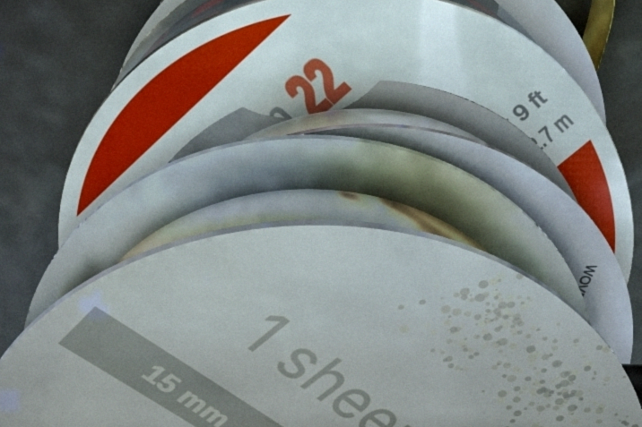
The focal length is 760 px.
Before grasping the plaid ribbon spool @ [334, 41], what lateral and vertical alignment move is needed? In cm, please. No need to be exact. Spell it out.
zero centimetres right, then four centimetres up
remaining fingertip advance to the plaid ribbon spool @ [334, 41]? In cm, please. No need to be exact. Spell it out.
two centimetres
